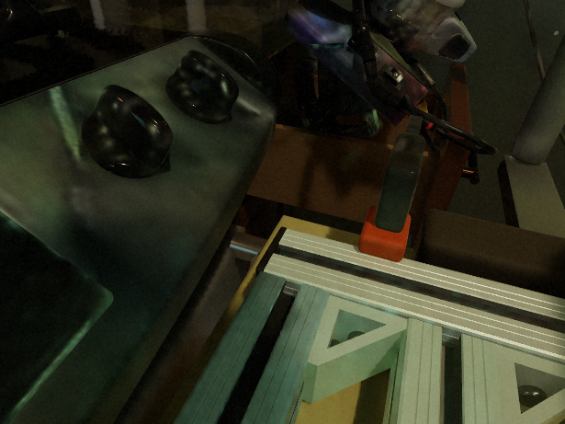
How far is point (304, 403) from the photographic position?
0.174 meters

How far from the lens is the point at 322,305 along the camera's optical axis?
0.563 ft

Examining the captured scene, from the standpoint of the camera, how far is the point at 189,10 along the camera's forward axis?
42.5 centimetres

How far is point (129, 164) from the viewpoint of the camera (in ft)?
0.627

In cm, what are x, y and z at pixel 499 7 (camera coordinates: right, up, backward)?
(29.2, 27.5, -49.5)

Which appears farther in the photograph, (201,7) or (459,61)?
(201,7)

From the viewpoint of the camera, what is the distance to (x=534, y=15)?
0.487 meters

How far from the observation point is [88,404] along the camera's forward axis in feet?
0.424

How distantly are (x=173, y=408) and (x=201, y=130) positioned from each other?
16.6cm

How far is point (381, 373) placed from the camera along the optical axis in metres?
0.186

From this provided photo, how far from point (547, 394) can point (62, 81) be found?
0.302 m

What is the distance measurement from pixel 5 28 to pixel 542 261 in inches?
13.70

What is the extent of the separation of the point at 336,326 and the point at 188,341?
0.187 meters

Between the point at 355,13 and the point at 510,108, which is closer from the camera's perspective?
the point at 355,13

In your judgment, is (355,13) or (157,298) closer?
(157,298)

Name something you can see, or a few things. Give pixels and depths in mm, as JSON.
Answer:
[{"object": "stove knob", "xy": [193, 74], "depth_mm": 246}]

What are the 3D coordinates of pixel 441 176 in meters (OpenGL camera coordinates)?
(0.148, 0.033, -0.341)

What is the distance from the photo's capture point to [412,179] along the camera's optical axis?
0.174 metres
